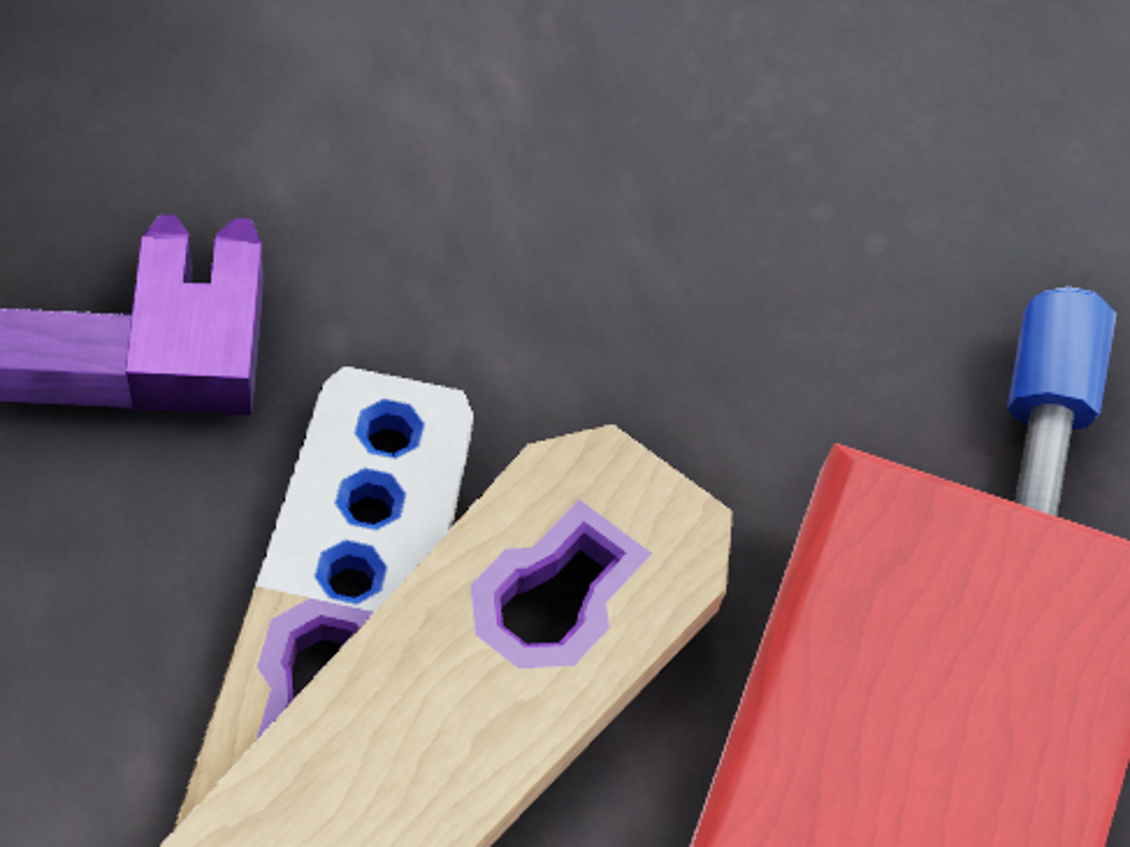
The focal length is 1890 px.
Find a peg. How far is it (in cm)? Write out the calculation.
Pixel: (1049, 358)
Edges: (1009, 391), (1099, 407)
Span in the image = √((1099 - 1009)² + (407 - 391)²) = 91 px
True span ≈ 1.7 cm
Depth = focal length × true span / span in the image = 1890 × 1.7 / 91 = 35.3 cm
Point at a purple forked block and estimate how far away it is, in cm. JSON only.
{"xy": [193, 332], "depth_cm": 36.7}
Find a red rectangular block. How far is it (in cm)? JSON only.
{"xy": [978, 671], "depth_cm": 32.4}
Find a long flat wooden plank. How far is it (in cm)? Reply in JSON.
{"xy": [298, 808], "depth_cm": 32.1}
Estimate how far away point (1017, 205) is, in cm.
40.0
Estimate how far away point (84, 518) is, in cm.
36.6
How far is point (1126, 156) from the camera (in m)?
0.406
